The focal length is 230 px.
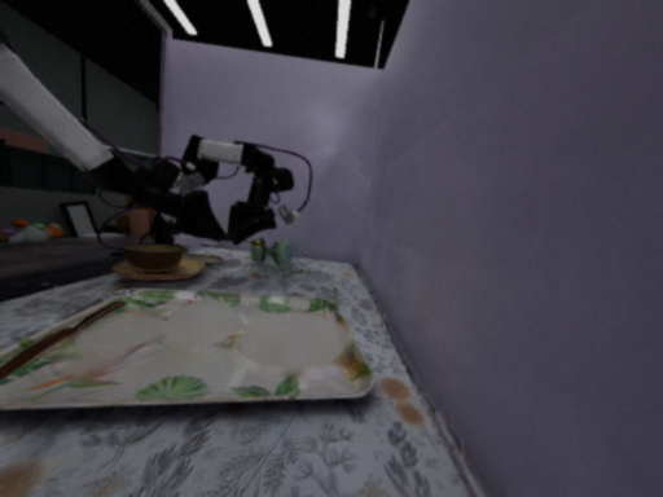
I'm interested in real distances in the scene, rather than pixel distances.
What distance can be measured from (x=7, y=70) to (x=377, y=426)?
0.719 meters

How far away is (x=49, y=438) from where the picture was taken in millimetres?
196

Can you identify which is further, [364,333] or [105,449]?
[364,333]

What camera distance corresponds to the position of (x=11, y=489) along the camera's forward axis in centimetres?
16.1

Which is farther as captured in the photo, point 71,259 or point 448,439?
point 71,259

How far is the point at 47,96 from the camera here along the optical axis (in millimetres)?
381

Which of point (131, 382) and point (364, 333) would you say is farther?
point (364, 333)

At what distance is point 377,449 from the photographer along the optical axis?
0.731ft

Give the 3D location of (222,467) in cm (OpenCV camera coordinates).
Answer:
(-9.2, 18.5, 19.1)

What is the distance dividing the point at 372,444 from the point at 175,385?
22.7 cm

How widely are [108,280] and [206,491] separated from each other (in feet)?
1.956

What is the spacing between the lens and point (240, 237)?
0.629 m

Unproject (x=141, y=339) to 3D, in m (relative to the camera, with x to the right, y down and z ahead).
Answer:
(-0.280, 0.135, 0.334)

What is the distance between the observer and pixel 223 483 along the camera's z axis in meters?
0.180

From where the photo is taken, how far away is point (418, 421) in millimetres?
262

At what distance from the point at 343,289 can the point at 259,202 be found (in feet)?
1.182

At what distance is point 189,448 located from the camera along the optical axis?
0.202 m

